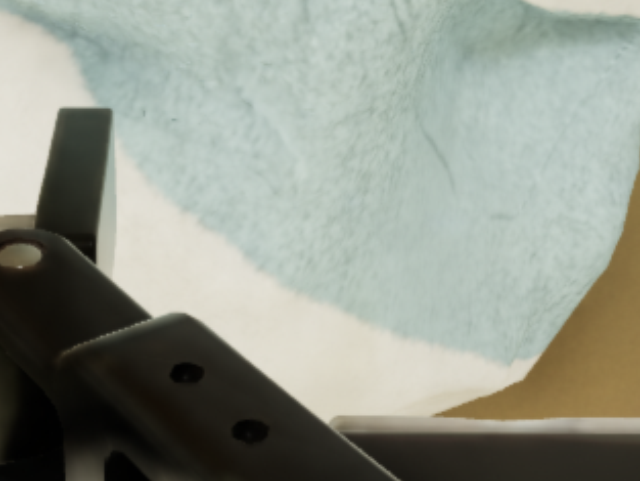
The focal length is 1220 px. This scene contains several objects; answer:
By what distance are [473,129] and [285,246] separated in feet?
0.22

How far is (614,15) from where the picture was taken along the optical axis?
0.943 feet

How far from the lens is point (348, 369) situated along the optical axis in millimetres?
294

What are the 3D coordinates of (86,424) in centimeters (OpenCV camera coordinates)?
(-1.9, 1.5, 10.0)

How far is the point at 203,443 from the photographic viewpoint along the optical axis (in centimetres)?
9.0

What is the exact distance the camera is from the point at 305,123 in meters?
0.25

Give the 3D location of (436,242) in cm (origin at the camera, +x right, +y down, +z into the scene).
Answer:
(2.8, 0.0, 30.1)

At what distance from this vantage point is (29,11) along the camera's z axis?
10.23 inches

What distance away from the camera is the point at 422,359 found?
1.004 feet

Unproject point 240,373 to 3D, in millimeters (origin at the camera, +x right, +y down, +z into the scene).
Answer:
(-6, 11, 97)

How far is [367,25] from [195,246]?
60 millimetres

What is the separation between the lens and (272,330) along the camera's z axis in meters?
0.28

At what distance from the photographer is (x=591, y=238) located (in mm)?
325

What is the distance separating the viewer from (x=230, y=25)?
0.789 ft
